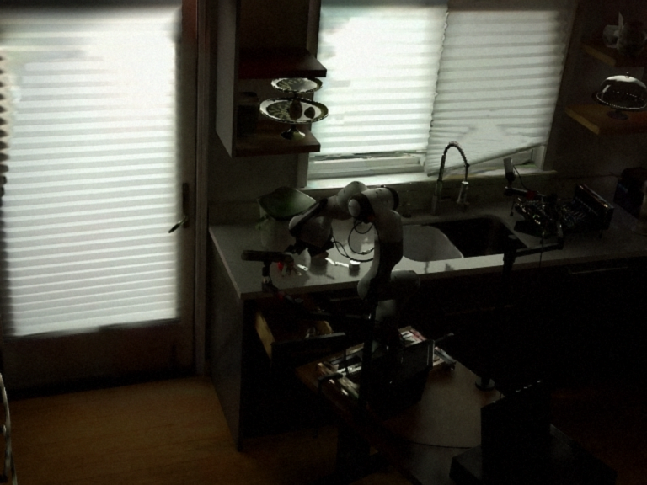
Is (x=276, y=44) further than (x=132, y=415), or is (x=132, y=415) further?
(x=132, y=415)

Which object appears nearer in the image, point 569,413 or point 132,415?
point 132,415

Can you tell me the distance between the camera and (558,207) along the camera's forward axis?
4.765 meters

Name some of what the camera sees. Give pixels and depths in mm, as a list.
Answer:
- dish rack (578, 212): 4722 mm
- glass dome (612, 88): 4493 mm
- tiered stand (275, 110): 3979 mm

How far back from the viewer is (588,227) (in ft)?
15.027

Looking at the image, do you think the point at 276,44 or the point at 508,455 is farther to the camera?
the point at 276,44

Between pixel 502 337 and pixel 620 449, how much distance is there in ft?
2.727

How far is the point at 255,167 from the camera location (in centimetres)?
429.9

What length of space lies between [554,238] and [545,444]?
5.331ft

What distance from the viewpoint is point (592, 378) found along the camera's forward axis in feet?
15.962

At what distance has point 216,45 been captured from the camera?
3951mm

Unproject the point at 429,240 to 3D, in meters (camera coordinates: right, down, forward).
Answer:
(0.544, -0.011, 4.619)

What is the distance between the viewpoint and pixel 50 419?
4.392 metres

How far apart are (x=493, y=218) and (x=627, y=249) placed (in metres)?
0.686

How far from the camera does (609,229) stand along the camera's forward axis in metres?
4.667

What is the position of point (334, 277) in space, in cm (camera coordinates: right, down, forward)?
(5.1, 15.7, 401.8)

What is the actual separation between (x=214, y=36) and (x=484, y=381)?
6.137ft

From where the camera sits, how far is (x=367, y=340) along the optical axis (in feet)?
10.428
